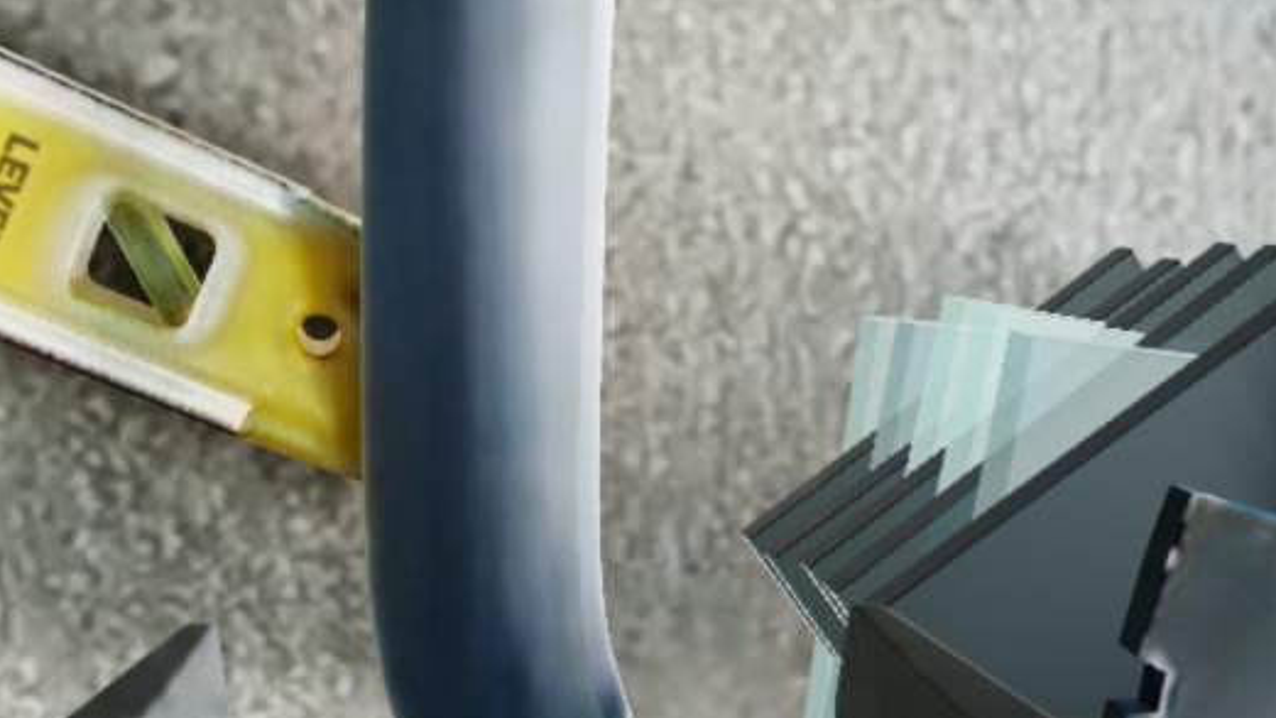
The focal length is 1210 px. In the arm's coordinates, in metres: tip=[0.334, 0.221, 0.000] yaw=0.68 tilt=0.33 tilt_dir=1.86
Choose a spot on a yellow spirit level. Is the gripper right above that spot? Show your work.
Yellow spirit level: pixel (248, 363)
Where the gripper would land: (467, 492)
Gap right in the image ≈ -0.033 m
Gap up in the image ≈ 0.013 m
Image right, in the arm's axes = (cos(yaw), sin(yaw)) = (cos(0.68), sin(0.68)) = (0.778, 0.629)
Image up, in the arm's axes = (-sin(yaw), cos(yaw)) = (-0.629, 0.778)
Move = gap right × image right + gap up × image up = -0.033 × (0.778, 0.629) + 0.013 × (-0.629, 0.778) = (-0.034, -0.011) m
Target = tip + move = (0.334, 0.221) + (-0.034, -0.011) = (0.300, 0.210) m
Length of the move = √((-0.034)² + (-0.011)²) = 0.036 m
Lined up (within 0.02 m)? 0.036 ≥ 0.02, so no
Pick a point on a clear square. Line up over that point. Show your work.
Clear square: pixel (1091, 381)
Where the gripper would land: (467, 492)
Gap right in the image ≈ 0.097 m
Gap up in the image ≈ 0.014 m
Image right, in the arm's axes = (cos(yaw), sin(yaw)) = (cos(0.68), sin(0.68)) = (0.778, 0.629)
Image up, in the arm's axes = (-sin(yaw), cos(yaw)) = (-0.629, 0.778)
Move = gap right × image right + gap up × image up = 0.097 × (0.778, 0.629) + 0.014 × (-0.629, 0.778) = (0.067, 0.072) m
Target = tip + move = (0.334, 0.221) + (0.067, 0.072) = (0.401, 0.293) m
Length of the move = √(0.067² + 0.072²) = 0.098 m
Lined up before moving (within 0.02 m)? 0.098 ≥ 0.02, so no
